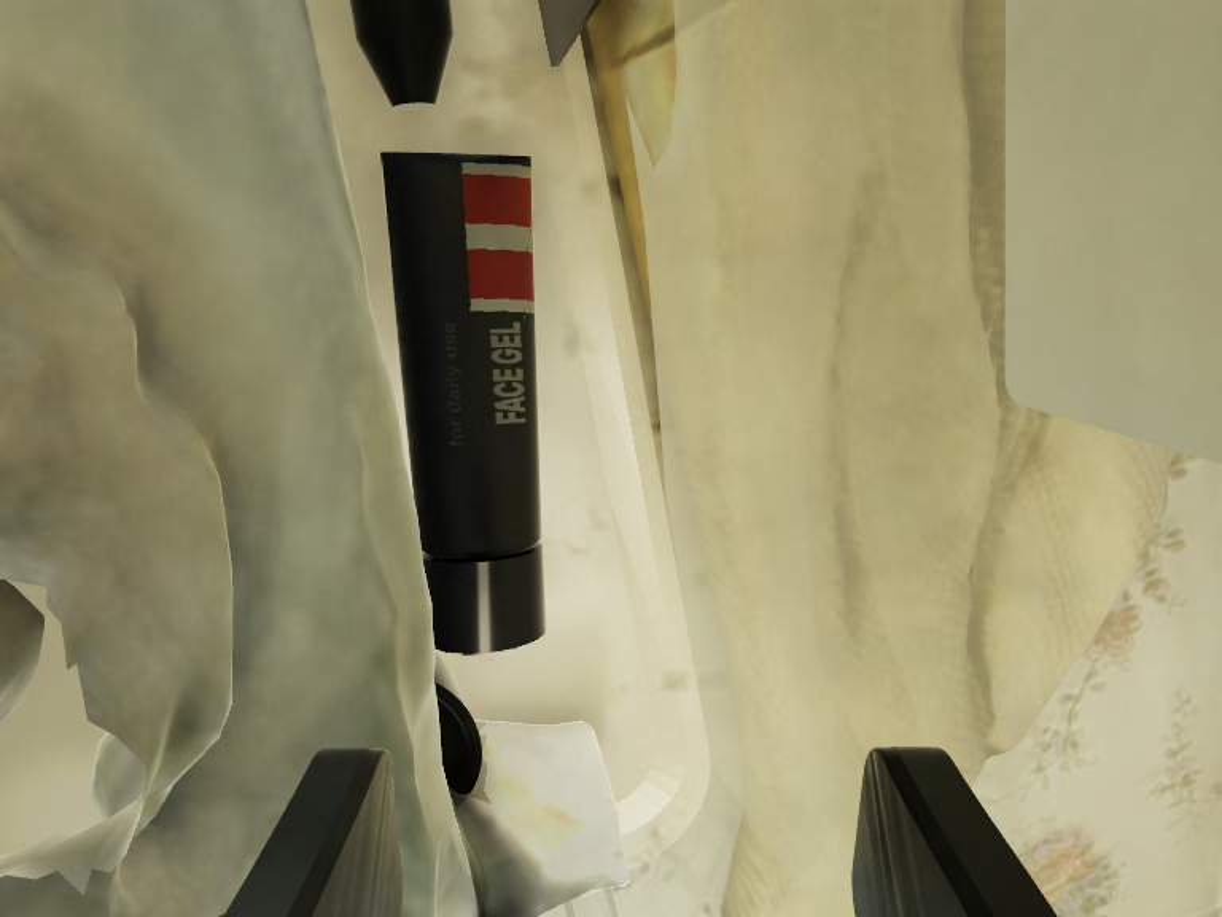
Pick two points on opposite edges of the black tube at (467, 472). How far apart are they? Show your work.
True size ≈ 12.4 cm
Edges: (455, 153), (475, 655)
Size in pixels = √((475 - 455)² + (655 - 153)²) = 502 px
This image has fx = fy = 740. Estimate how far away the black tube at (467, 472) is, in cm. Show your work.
Distance = focal length × true size / size in pixels = 740 × 12.4 / 502 = 18.3 cm
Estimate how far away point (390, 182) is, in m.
0.179
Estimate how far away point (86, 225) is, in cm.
9.6
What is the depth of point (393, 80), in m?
0.169
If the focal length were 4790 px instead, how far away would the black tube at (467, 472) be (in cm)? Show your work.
Distance = focal length × true size / size in pixels = 4790 × 12.4 / 502 = 118.3 cm
